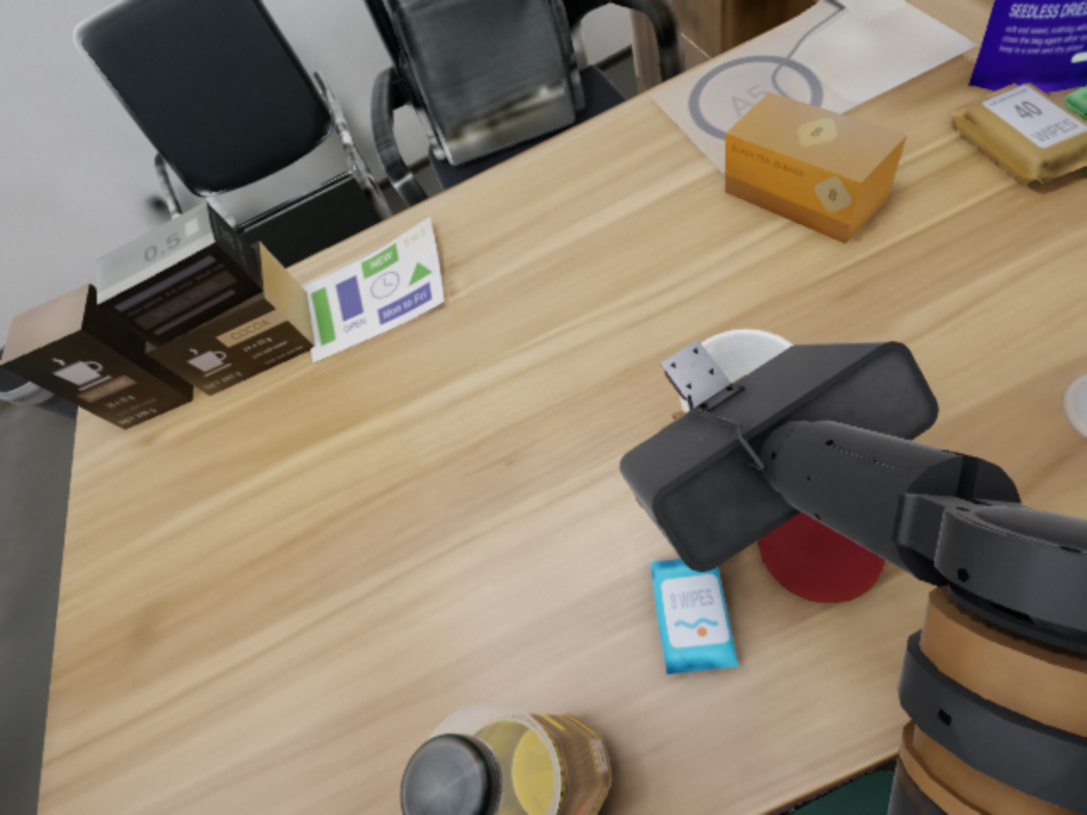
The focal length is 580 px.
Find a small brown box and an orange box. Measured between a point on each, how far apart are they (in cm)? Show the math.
Small brown box: pixel (216, 352), depth ≈ 67.6 cm
Orange box: pixel (843, 185), depth ≈ 54.5 cm
Offset in the image plane ≈ 67.4 cm
Depth offset = 67.6 - 54.5 = 13.1 cm
Straight-line distance = sqrt(offset in the image plane^2 + depth offset^2) = sqrt(67.4^2 + 13.1^2) = 68.7 cm
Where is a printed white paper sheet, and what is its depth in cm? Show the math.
Position in the image: (357, 289)
Opposite edges: (312, 328), (437, 258)
Size in the image = sqrt((437 - 312)^2 + (328 - 258)^2) = 143 px
Actual size ≈ 18.1 cm
Distance = focal length * actual size / size in the image = 580 * 18.1 / 143 = 73.4 cm
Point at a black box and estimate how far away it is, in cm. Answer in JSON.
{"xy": [180, 262], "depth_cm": 58.3}
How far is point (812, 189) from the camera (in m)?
0.574
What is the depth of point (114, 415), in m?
0.712
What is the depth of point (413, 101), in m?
1.287
